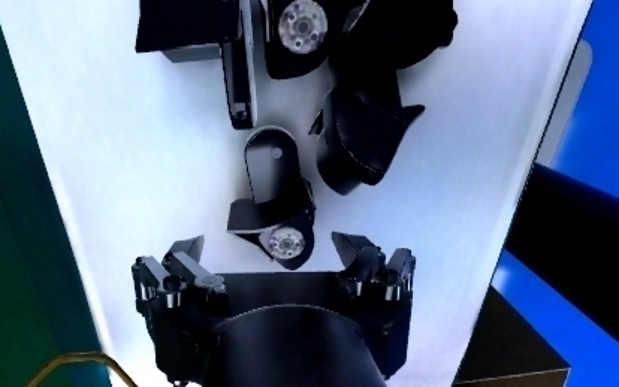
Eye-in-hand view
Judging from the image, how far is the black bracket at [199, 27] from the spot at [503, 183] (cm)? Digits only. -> 27.4
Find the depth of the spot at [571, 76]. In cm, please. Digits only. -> 81.2
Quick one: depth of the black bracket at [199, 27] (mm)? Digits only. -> 179
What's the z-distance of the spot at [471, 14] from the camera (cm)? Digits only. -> 25.9
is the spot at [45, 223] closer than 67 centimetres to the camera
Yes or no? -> Yes
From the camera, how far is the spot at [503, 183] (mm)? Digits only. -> 318
